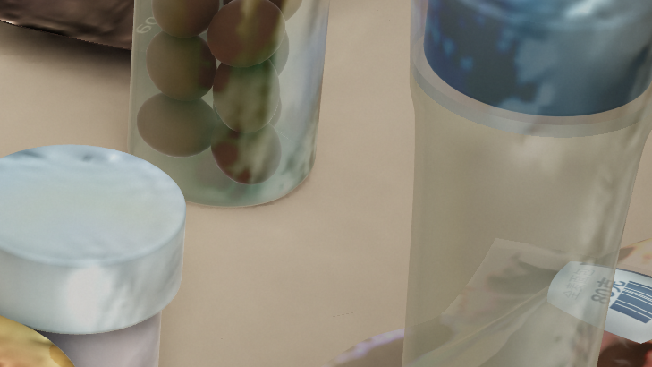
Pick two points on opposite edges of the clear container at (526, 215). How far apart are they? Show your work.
Real size ~ 4.4 cm
Opposite edges: (411, 224), (623, 230)
Size in the image = sqrt((623 - 411)**2 + (230 - 224)**2) = 212 px
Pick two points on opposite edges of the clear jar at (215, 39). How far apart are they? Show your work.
Real size ~ 5.1 cm
Opposite edges: (132, 34), (325, 47)
Size in the image = sqrt((325 - 132)**2 + (47 - 34)**2) = 193 px
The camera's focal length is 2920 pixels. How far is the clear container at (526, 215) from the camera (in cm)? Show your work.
Distance from the camera = focal length * real size / size in the image = 2920 * 4.4 / 212 = 60.6 cm
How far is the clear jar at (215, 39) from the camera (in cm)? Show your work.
Distance from the camera = focal length * real size / size in the image = 2920 * 5.1 / 193 = 77.2 cm
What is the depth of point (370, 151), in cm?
81.2
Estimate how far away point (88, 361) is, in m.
0.671
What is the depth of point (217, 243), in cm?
76.8
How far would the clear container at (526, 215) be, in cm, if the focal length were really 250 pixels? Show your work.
Distance from the camera = focal length * real size / size in the image = 250 * 4.4 / 212 = 5.2 cm
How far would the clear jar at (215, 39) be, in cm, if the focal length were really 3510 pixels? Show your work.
Distance from the camera = focal length * real size / size in the image = 3510 * 5.1 / 193 = 92.8 cm
